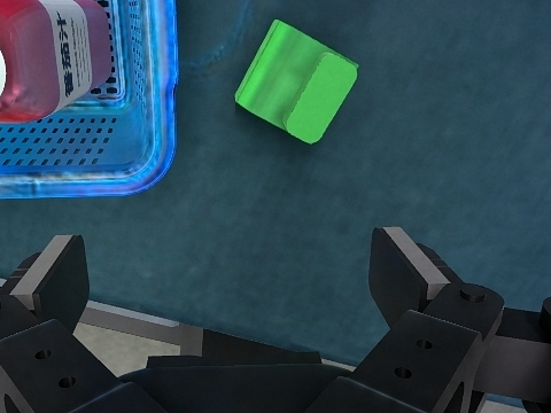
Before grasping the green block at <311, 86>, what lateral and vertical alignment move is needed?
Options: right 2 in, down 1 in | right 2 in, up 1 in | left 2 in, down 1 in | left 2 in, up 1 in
right 2 in, up 1 in
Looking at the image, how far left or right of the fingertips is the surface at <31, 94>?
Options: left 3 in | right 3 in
left 3 in
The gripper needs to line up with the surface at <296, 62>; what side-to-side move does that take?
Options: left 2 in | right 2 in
right 2 in
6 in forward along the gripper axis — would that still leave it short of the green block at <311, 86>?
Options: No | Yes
Yes
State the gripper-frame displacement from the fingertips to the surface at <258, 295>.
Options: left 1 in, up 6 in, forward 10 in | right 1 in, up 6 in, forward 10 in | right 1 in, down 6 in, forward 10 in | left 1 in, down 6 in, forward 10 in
right 1 in, down 6 in, forward 10 in
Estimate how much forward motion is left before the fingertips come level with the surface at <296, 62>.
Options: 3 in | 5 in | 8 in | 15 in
8 in
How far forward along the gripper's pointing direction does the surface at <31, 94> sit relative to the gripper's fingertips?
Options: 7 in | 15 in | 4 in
4 in
